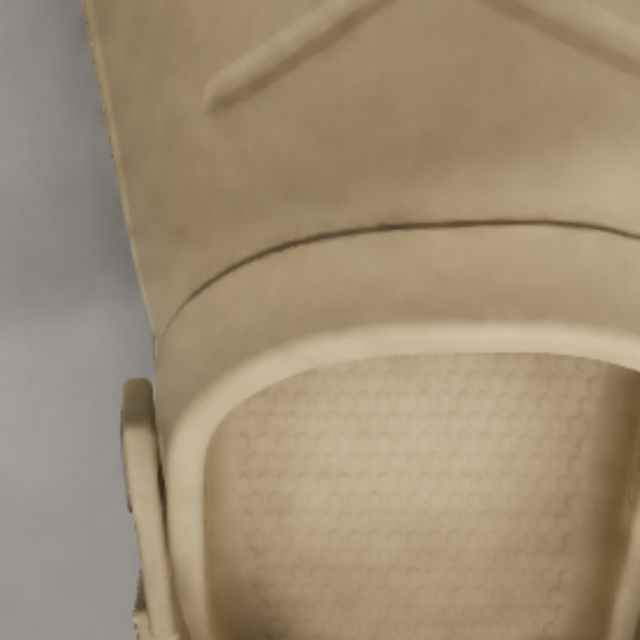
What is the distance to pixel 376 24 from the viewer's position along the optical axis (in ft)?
0.449

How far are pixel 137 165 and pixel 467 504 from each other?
0.093 metres

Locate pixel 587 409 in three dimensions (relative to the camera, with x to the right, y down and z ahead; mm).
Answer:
(46, 16, 206)

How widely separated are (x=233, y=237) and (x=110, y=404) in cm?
11.7

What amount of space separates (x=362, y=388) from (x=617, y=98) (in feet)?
0.295

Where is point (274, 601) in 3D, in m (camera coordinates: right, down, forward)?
(-0.008, 0.053, 0.229)

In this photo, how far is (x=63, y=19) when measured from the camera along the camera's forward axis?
0.708 feet

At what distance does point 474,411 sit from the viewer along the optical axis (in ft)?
0.690

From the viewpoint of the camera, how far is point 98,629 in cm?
28.3

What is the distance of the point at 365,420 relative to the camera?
213mm

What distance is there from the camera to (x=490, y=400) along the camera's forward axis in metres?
0.209

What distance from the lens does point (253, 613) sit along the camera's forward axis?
0.754ft

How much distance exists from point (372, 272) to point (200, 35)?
0.038 metres

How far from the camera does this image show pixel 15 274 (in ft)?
0.789

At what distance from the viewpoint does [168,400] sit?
0.538 feet

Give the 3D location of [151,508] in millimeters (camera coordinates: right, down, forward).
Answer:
(-25, 29, 186)
